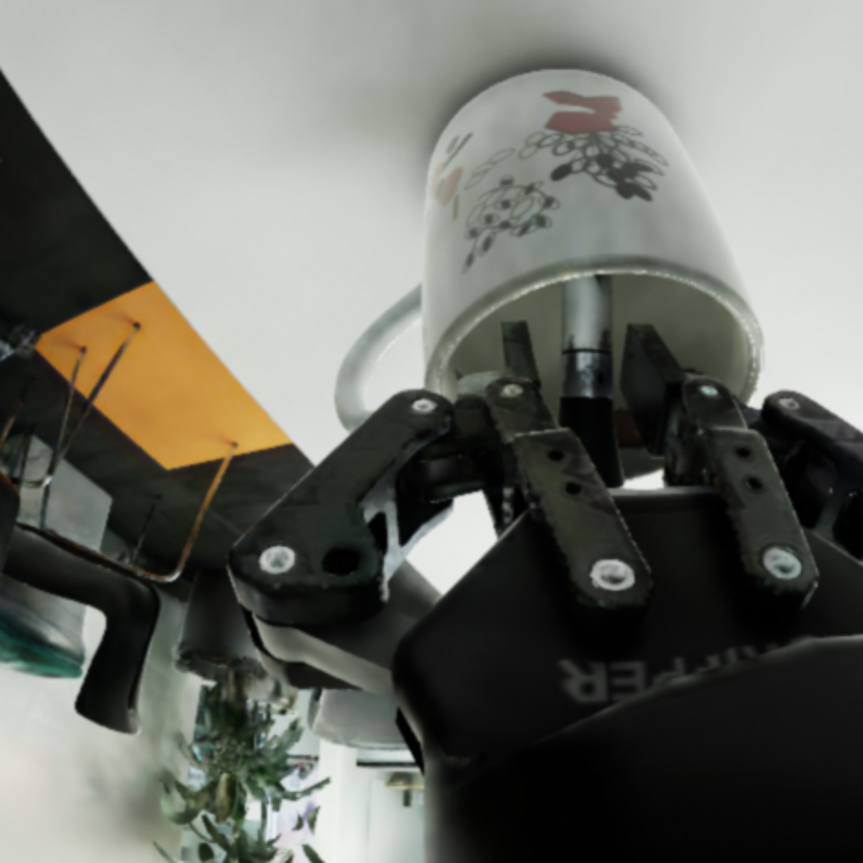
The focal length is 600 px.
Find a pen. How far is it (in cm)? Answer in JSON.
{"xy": [593, 306], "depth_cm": 16.6}
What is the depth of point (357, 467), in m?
0.102
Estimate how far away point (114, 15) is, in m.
0.154
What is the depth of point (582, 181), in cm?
13.1
